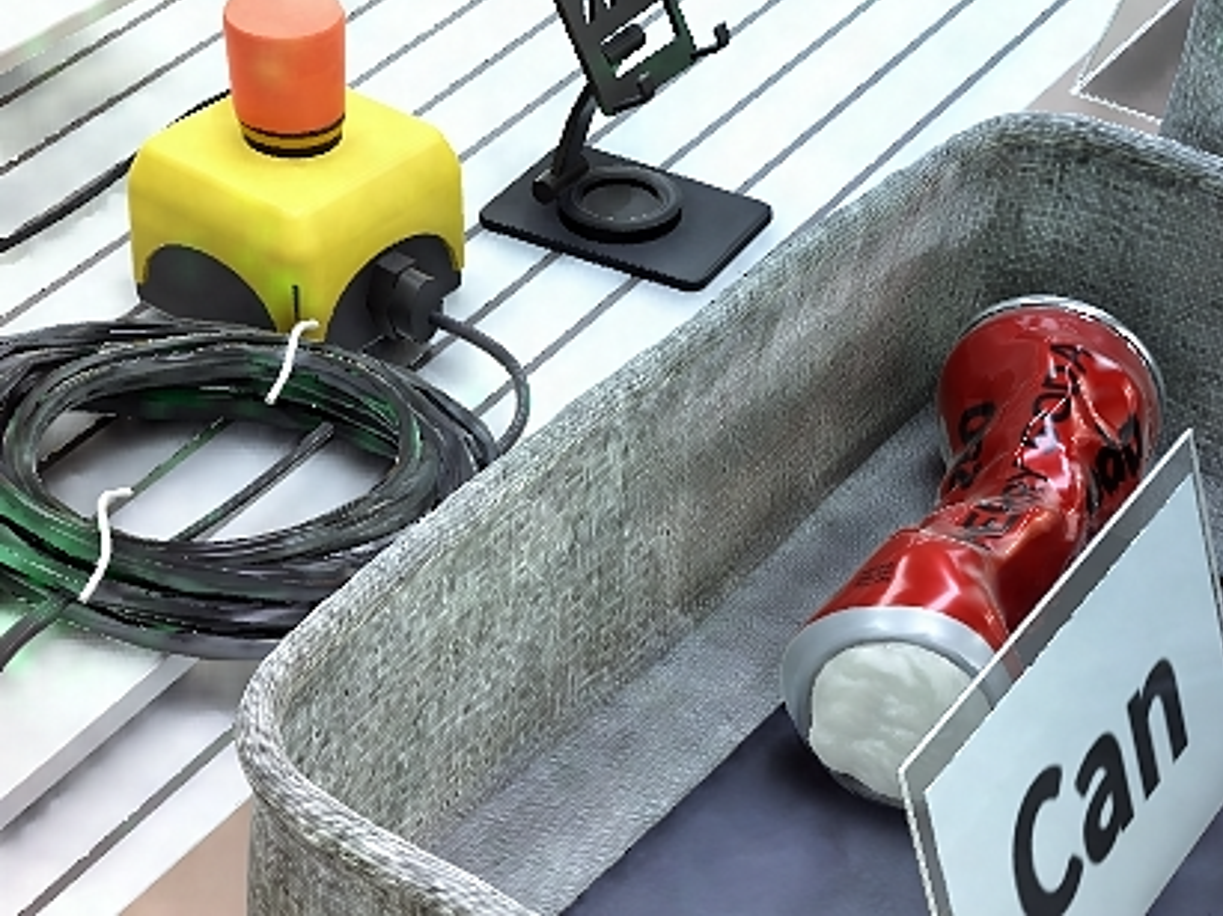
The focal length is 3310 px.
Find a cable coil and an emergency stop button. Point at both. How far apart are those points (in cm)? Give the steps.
Cable coil: pixel (287, 376), depth ≈ 97.3 cm
Emergency stop button: pixel (275, 218), depth ≈ 100.3 cm
Difference across the image ≈ 4.8 cm
Depth difference = 100.3 - 97.3 = 3.0 cm
Straight-line distance = √(difference across the image² + depth difference²) = √(4.8² + 3.0²) = 5.7 cm
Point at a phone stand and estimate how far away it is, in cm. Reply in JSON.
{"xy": [608, 227], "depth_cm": 110.1}
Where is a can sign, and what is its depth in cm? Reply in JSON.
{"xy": [1078, 685], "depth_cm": 62.3}
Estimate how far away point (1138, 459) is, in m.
0.72
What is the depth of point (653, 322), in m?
1.08
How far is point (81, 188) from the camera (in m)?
1.12
